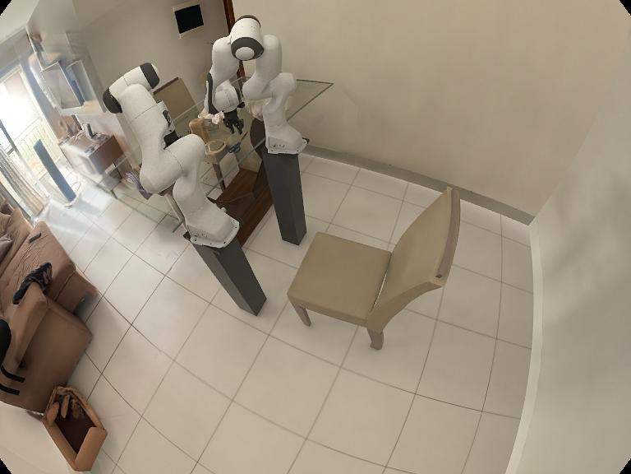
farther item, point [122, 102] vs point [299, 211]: point [299, 211]
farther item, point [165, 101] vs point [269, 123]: point [165, 101]
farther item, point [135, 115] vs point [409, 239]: point [409, 239]
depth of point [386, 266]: 127.5 centimeters
